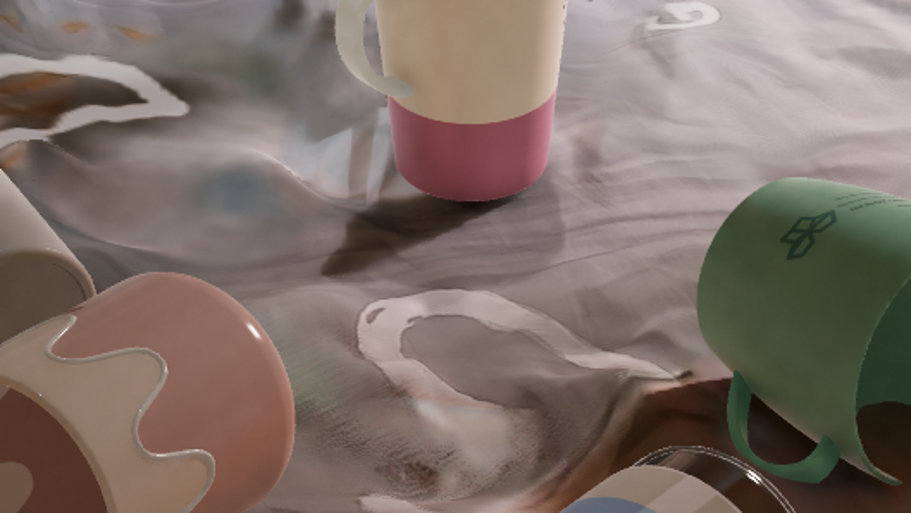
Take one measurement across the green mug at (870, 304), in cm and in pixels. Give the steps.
Physical span ~ 9.6 cm
Endpoints: (829, 473), (898, 196)
Apparent span = sqrt((898 - 829)**2 + (473 - 196)**2) = 285 px
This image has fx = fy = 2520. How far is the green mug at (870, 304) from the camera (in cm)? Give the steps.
Depth = focal length * physical span / apparent span = 2520 * 9.6 / 285 = 84.9 cm
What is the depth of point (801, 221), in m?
0.86
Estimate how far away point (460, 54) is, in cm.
94.6
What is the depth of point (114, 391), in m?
0.73
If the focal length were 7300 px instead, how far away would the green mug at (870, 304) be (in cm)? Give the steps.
Depth = focal length * physical span / apparent span = 7300 * 9.6 / 285 = 245.9 cm
